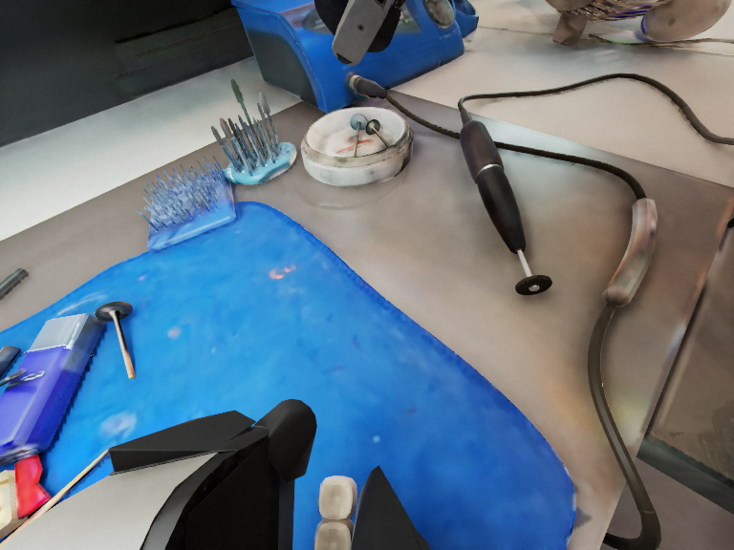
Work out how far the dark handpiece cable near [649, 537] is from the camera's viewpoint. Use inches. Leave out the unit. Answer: 3.4
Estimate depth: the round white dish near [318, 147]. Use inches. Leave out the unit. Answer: 9.1
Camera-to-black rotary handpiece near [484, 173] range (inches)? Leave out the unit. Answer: 7.0
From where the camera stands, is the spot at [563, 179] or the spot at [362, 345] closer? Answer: spot at [362, 345]
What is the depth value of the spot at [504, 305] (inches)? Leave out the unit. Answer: 5.4
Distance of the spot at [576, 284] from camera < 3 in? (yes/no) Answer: no
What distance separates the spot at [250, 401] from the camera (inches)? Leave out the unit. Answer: 4.6
